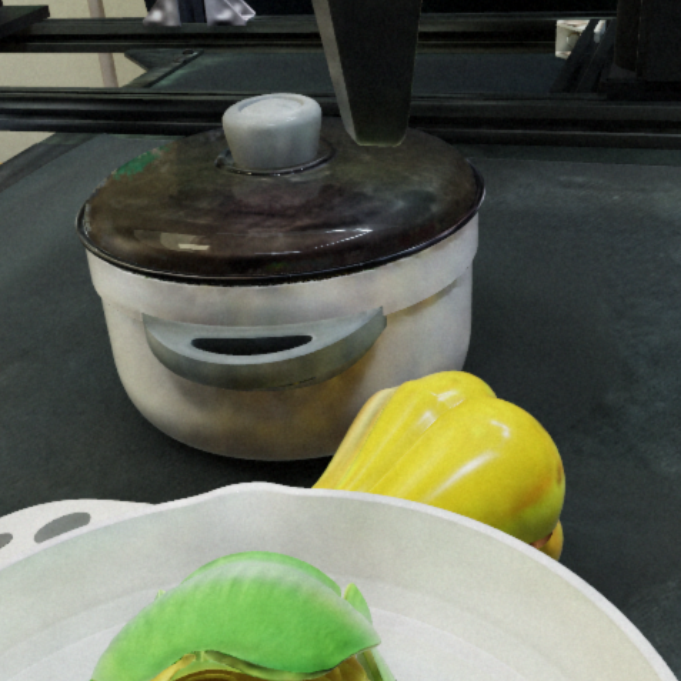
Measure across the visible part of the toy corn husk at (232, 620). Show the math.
Physical size ≈ 2.7 cm
Endpoints: (118, 633), (353, 607)
Size in the image = √((353 - 118)² + (633 - 607)²) = 236 px
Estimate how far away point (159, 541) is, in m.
0.177
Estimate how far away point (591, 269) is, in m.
0.385
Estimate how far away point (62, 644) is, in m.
0.175
